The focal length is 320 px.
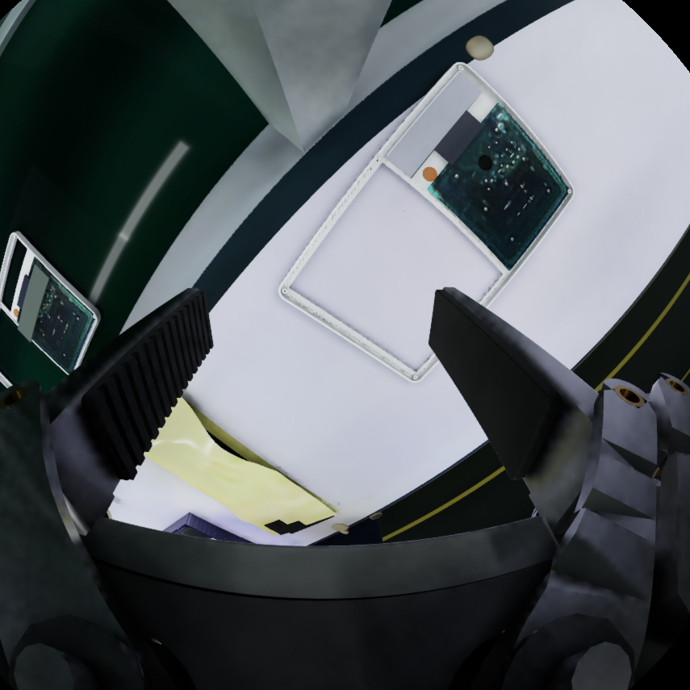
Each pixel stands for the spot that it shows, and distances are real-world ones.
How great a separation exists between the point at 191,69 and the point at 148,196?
0.410 feet

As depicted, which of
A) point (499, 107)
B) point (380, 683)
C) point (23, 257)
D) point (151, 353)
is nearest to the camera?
point (380, 683)

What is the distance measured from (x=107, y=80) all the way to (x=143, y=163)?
108mm

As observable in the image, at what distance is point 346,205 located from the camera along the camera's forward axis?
0.240 m

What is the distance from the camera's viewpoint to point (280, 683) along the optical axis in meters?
0.012

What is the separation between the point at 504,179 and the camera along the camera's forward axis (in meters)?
0.233

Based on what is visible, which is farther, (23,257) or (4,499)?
(23,257)

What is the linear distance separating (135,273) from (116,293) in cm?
3.5

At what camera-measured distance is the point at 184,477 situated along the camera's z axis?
37.4 centimetres

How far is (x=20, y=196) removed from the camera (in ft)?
0.626

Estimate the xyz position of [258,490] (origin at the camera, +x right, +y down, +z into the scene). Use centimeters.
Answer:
(-11.7, 20.2, 39.6)

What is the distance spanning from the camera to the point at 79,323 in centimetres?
26.6

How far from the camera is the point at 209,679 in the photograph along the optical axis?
0.44 inches

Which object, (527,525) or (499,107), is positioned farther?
(499,107)

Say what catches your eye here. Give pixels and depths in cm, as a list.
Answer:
- yellow sheet (185, 435): 32.6 cm

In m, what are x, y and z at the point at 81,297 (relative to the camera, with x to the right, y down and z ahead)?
(-0.281, -0.053, 0.253)

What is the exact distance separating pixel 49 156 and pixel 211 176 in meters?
0.202

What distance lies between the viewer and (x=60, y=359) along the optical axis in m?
0.284
